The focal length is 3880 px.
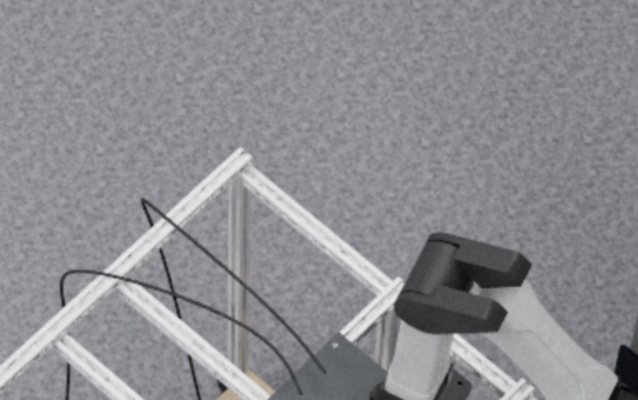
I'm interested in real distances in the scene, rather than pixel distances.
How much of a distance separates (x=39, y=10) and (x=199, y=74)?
25.0 cm

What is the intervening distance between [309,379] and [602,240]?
0.943 metres

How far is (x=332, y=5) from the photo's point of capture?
5510 millimetres

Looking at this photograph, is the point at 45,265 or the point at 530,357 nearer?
the point at 530,357

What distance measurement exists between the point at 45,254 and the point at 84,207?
0.294 ft

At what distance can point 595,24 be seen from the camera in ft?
18.063

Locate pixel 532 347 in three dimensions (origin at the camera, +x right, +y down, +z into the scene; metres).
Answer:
(0.225, 0.155, 4.093)

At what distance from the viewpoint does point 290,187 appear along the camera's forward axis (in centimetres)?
536.2

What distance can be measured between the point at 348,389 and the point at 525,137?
39.61 inches

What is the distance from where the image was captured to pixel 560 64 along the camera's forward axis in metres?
5.471

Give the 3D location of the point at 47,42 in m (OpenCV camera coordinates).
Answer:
(-0.383, -0.222, 5.469)

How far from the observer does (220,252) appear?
5309 millimetres

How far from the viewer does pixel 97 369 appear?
452.5cm

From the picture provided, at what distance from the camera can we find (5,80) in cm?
543.6

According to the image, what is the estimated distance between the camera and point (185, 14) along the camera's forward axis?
18.038 feet

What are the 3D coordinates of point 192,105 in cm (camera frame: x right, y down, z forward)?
(-17.7, -13.2, 542.3)

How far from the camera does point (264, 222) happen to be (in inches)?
210.00

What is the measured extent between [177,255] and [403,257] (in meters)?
0.310

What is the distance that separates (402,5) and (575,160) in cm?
34.6

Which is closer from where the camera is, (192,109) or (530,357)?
(530,357)
